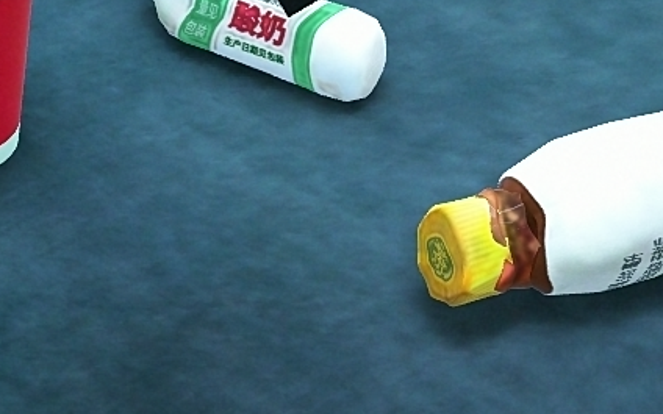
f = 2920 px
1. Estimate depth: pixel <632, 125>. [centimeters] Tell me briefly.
Pixel <632, 125> sits 123 cm from the camera.
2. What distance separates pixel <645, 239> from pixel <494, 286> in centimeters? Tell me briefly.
The distance of pixel <645, 239> from pixel <494, 286> is about 7 cm.
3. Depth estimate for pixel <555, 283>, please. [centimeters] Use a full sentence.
Relative to the camera, pixel <555, 283> sits at a depth of 121 cm.
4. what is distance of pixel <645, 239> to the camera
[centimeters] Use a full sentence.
As far as I can tell, pixel <645, 239> is 121 cm from the camera.
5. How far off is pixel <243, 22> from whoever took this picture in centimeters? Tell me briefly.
The z-distance from the camera to pixel <243, 22> is 133 cm.
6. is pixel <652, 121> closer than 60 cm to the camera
no
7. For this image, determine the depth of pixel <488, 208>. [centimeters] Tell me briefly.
Along the camera's viewing axis, pixel <488, 208> is 120 cm out.
